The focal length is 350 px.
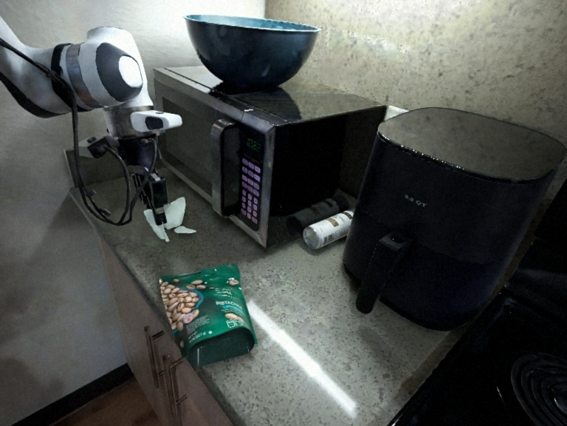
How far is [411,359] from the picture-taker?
538 mm

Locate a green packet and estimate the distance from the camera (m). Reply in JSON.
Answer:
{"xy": [197, 326], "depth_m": 0.495}

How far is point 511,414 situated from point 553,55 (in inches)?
21.75

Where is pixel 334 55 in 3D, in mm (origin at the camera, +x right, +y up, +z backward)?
(132, 405, -887)

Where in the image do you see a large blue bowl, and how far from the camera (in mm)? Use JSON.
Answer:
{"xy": [247, 52], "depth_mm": 653}

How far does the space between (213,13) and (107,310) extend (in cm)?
96.9

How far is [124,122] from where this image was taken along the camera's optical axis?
2.011 feet

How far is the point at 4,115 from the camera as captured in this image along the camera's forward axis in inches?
28.84

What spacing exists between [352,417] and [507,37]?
671 mm

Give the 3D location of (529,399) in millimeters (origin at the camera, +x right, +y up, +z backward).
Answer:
(306, -231, -430)

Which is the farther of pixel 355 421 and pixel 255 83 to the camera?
pixel 255 83

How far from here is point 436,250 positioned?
20.40 inches

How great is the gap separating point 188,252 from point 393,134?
0.450 meters

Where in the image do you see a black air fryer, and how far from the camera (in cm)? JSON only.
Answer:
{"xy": [427, 218], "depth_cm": 51.3}

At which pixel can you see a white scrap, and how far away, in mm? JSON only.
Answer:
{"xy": [172, 213], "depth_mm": 741}

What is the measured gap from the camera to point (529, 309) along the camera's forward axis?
566 millimetres

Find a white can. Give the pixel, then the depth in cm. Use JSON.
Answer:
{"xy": [335, 223], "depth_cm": 75.5}

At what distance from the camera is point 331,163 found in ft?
2.336

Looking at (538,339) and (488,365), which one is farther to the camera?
(538,339)

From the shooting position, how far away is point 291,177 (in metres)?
0.650

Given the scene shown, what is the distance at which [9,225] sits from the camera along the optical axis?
0.836 meters

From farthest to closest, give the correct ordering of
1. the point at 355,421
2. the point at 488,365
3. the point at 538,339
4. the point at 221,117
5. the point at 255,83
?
the point at 255,83 → the point at 221,117 → the point at 538,339 → the point at 488,365 → the point at 355,421
